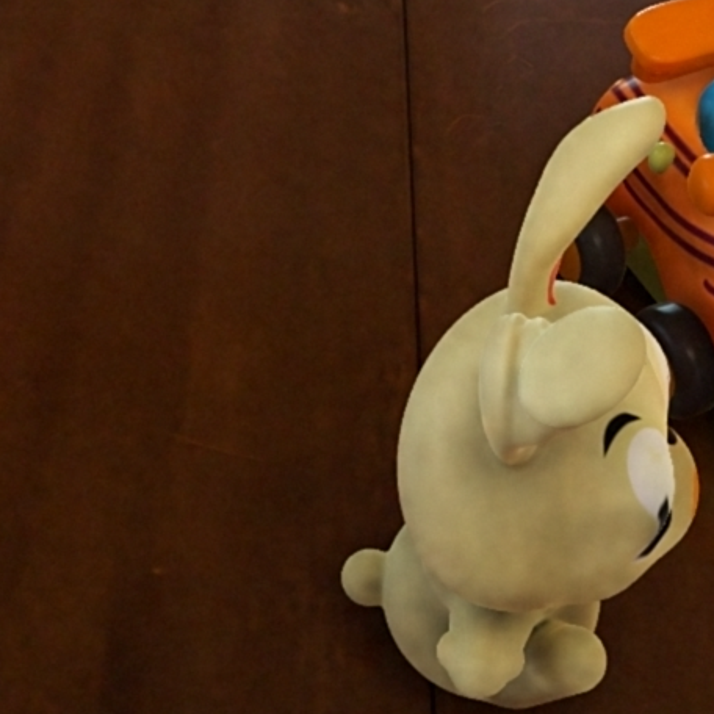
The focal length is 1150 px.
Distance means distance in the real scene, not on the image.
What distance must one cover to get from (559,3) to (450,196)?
4.44 inches

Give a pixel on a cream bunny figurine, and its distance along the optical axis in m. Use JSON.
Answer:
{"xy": [537, 385], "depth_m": 0.143}

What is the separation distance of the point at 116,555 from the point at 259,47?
20.2cm

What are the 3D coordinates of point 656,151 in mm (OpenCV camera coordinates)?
(74, -51, 289)

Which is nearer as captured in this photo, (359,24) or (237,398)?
(237,398)

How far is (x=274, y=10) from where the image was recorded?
41.2 cm

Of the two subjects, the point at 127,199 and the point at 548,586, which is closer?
the point at 548,586

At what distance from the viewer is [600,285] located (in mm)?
303

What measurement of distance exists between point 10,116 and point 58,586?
0.17 meters

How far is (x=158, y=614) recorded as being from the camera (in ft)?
0.84

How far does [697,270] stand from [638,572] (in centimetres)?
10.5

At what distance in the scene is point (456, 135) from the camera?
369 millimetres

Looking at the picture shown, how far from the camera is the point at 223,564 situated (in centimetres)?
26.5

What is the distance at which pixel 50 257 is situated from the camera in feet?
1.08

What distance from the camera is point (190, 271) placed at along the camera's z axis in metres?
0.33

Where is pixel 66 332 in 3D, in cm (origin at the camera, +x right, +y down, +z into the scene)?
(-7.8, -0.7, 31.1)

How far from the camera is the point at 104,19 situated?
406mm

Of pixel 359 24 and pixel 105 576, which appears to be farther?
pixel 359 24
